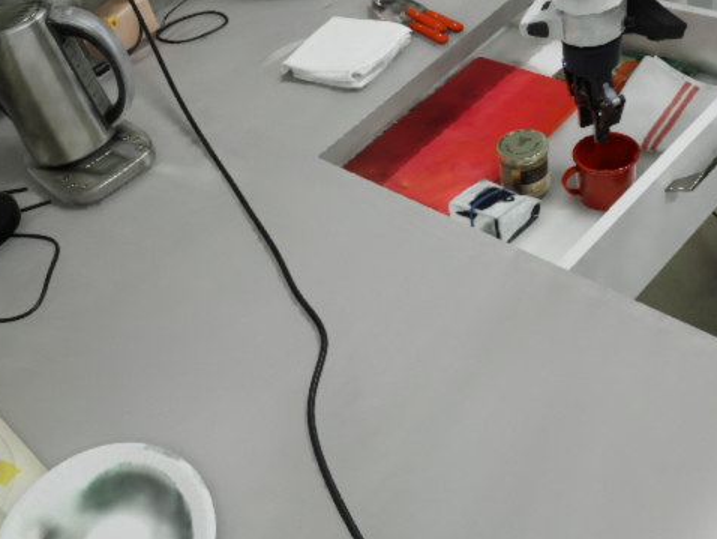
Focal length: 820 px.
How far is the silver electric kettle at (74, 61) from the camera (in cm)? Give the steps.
Actual size ≈ 19.9 cm
Edges: (1, 100), (118, 39)
Size in the image = √((118 - 1)² + (100 - 39)²) = 132 px
Distance from the camera = focal length × actual size / size in the image = 820 × 19.9 / 132 = 123.6 cm
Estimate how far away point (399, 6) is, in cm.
137.9
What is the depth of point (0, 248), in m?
1.23
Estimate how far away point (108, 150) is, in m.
1.29
